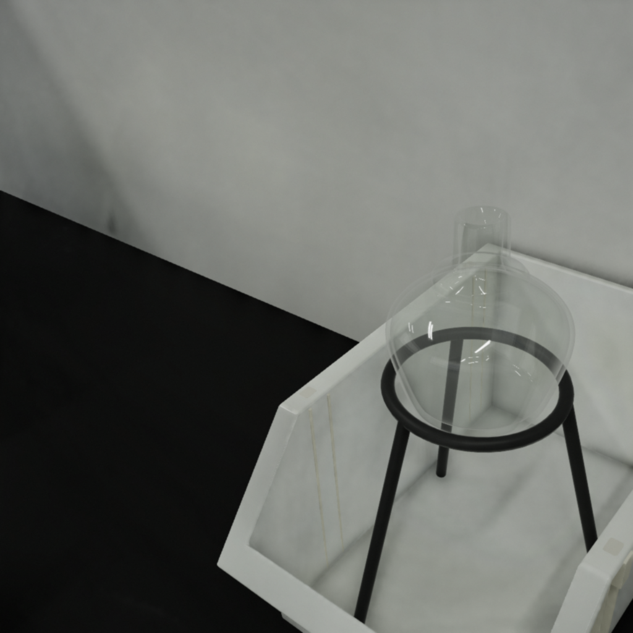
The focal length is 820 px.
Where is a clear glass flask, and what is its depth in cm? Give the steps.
Location: (458, 329)
Edge pixels: (423, 420), (528, 270)
Apparent size = sqrt((528 - 423)**2 + (420 - 270)**2) = 183 px
Physical size ~ 7.2 cm
Distance = focal length * physical size / apparent size = 820 * 7.2 / 183 = 32.3 cm
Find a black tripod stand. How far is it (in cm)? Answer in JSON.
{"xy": [380, 528], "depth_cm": 35.2}
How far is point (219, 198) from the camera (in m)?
0.61
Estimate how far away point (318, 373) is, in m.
0.56
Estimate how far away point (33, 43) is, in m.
0.67
